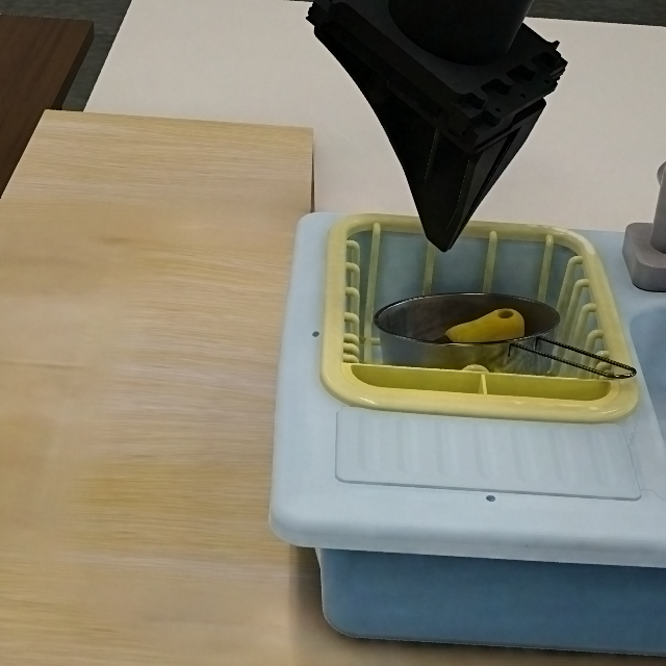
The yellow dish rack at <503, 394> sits 66.3 centimeters from the camera.
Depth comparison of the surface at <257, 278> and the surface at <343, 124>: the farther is the surface at <343, 124>.
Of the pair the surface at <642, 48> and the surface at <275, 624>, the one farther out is the surface at <642, 48>.
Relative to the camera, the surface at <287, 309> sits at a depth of 71.5 centimeters.
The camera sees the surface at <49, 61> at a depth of 130.0 centimeters.
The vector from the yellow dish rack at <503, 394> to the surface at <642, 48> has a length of 81.9 centimeters.
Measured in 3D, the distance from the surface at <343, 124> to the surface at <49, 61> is 30.8 centimeters.
